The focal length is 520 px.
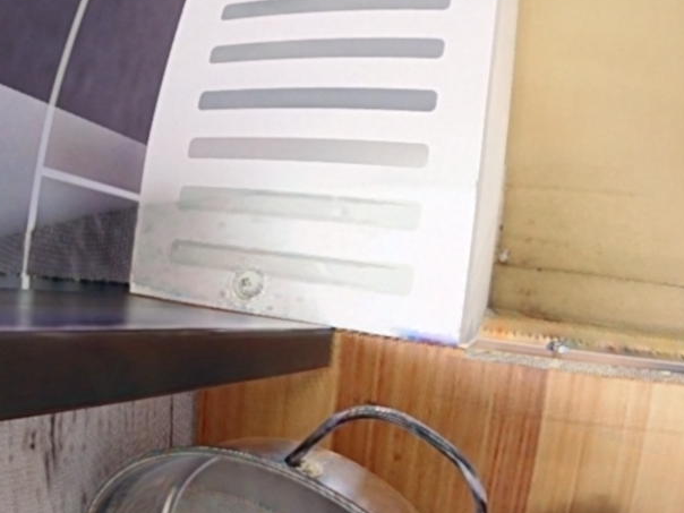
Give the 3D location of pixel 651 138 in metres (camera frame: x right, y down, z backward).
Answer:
(0.147, -0.060, -0.218)

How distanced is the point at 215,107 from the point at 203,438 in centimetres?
11.2

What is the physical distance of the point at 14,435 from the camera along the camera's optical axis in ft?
0.323

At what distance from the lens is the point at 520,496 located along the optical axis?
0.130m

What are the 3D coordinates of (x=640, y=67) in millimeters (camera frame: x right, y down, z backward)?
(145, -98, -220)

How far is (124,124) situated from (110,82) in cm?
1.6

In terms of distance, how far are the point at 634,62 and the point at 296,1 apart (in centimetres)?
16.9

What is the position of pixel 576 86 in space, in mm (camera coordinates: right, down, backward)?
(113, -86, -231)

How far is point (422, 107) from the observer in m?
0.150

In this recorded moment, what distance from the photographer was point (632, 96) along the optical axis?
221 mm

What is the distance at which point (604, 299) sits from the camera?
0.217m

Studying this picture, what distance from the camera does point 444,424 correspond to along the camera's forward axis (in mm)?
139

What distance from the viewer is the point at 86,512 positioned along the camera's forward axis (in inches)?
4.03

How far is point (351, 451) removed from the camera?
0.484ft

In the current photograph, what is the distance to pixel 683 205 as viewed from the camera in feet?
0.689
